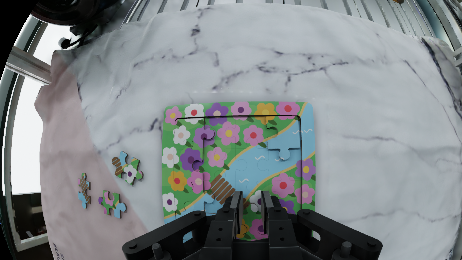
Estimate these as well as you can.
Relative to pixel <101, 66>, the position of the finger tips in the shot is lower.
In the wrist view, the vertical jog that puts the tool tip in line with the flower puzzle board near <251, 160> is 4 cm up.
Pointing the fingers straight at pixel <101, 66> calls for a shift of 22 cm to the left and 17 cm up.
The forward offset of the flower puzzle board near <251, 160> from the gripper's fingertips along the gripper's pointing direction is 2 cm.
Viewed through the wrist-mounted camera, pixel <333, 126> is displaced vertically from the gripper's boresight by 7 cm up.
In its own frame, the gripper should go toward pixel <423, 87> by 26 cm to the right and 14 cm up.
